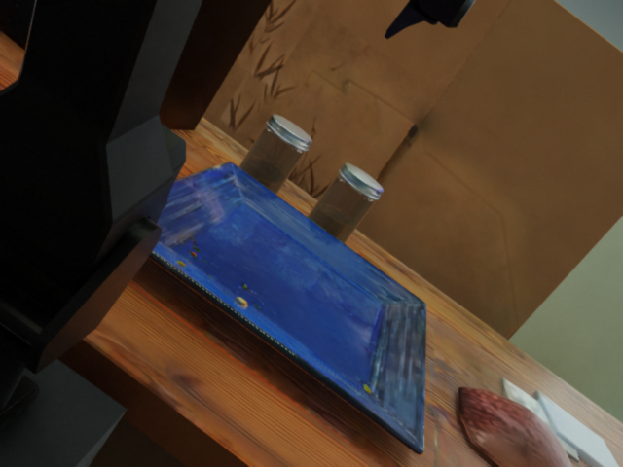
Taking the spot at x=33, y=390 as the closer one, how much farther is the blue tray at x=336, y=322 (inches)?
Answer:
~11 inches
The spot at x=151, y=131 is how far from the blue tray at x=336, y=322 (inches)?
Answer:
~15 inches
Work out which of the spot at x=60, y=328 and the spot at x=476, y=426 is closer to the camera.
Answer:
The spot at x=60, y=328
